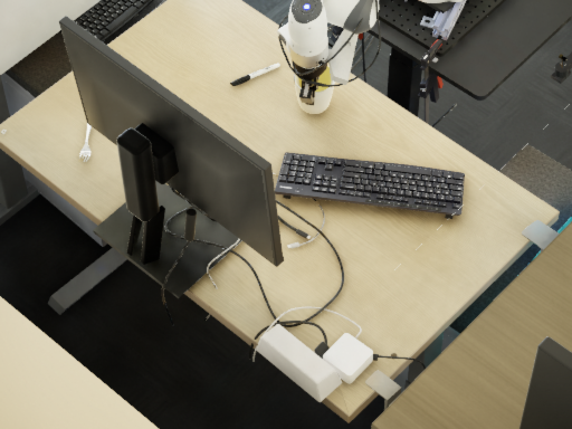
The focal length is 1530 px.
How far apart, point to point, are the point at <101, 321> and the black monitor seen at <165, 136>? Answer in a sentence.

The distance from the point at <101, 321> to the black monitor seen at <165, 136> is 1.18m.

What distance separates the point at <144, 62> from the camera? Answer in a sentence.

In camera coordinates, the point at <144, 62> has a depth of 3.86m.

If I'm looking through this camera, how far away is the black monitor seen at <165, 136>? Answer in a sentence.

The distance between the lens and the black monitor seen at <165, 136> is 3.22m.

whats closer to the camera the small white power adapter seen at <351, 364> or the point at <194, 355>
Answer in a sentence.

In the depth comparison of the small white power adapter seen at <351, 364> and the point at <194, 355>, the closer one is the small white power adapter seen at <351, 364>.

